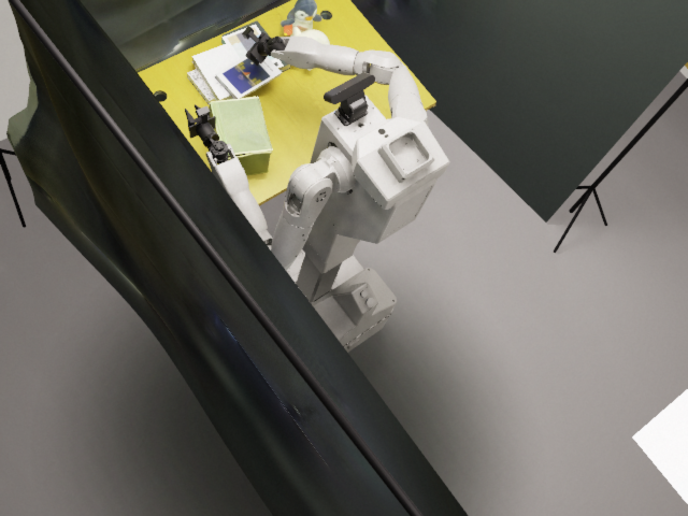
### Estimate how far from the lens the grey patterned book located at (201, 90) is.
3.52 m

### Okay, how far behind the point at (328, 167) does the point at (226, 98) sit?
0.81 m

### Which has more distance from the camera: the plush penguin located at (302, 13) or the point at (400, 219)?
The plush penguin located at (302, 13)

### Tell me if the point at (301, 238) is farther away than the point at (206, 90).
Nope

